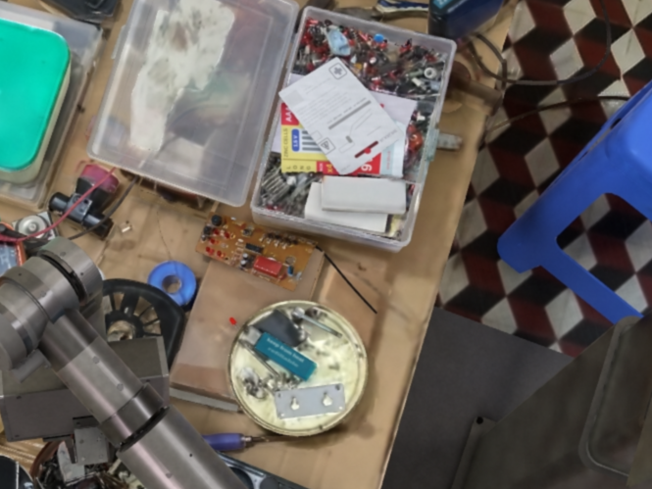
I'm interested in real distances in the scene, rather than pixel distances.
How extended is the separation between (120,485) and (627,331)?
534mm

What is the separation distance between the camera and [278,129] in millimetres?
1263

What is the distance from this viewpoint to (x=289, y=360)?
1268 mm

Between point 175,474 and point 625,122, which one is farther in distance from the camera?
point 625,122

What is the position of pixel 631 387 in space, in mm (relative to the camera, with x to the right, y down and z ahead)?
(269, 126, 1073)

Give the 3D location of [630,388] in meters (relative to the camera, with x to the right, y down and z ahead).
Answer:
(0.269, 0.127, 1.075)

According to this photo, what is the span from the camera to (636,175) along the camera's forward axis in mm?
1591

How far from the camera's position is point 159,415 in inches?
36.45

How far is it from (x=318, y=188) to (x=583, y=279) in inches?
29.59

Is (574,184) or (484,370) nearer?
(574,184)

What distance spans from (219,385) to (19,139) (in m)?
0.338

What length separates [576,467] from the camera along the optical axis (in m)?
1.172

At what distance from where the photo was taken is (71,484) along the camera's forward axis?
1.229 metres

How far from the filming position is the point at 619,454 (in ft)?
3.585

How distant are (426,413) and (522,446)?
1.369 ft

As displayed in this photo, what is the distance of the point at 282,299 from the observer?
1303 millimetres

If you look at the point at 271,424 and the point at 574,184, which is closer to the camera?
the point at 271,424
